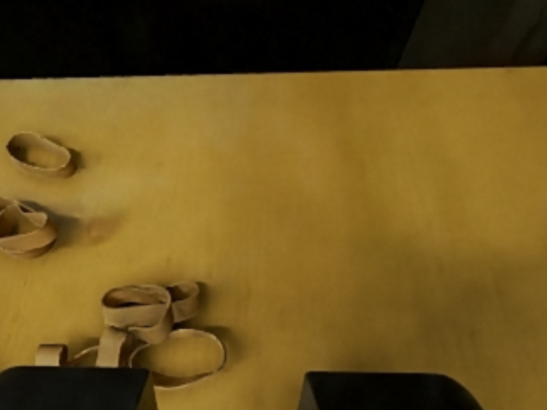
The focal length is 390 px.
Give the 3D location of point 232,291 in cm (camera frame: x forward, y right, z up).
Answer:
(22.5, -2.7, -5.2)

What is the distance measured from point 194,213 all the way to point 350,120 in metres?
0.139

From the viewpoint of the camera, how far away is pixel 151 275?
0.225m

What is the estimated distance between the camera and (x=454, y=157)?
0.295m

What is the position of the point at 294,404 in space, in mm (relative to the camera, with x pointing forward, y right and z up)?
(194, 9, -104)

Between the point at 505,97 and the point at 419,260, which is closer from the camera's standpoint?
the point at 419,260

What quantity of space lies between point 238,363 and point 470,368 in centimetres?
12.4

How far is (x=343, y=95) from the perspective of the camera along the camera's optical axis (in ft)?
1.058

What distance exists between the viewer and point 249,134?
0.963 ft

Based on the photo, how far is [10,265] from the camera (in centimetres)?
22.0

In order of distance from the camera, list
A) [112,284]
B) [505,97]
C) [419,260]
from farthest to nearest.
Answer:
[505,97] → [419,260] → [112,284]

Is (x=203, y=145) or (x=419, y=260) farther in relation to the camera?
(x=203, y=145)

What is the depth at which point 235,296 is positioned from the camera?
0.223 m

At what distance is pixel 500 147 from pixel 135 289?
270 millimetres

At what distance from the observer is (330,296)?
229mm

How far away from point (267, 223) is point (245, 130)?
82 millimetres

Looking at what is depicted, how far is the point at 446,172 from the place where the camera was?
0.287 m
